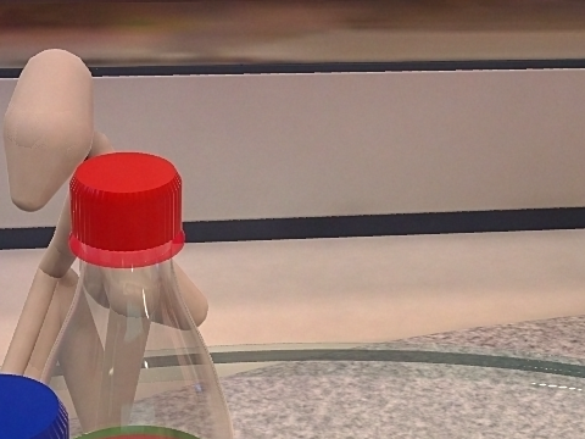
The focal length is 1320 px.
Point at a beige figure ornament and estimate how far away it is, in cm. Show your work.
Location: (31, 132)
Edges: (28, 61), (65, 182)
Apparent size = sqrt((65 - 28)^2 + (182 - 61)^2) = 127 px
Real size ≈ 4.6 cm
Distance = focal length * real size / apparent size = 1320 * 4.6 / 127 = 47.8 cm
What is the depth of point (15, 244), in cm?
167.6
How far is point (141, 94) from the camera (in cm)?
159.0
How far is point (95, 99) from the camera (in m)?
1.583
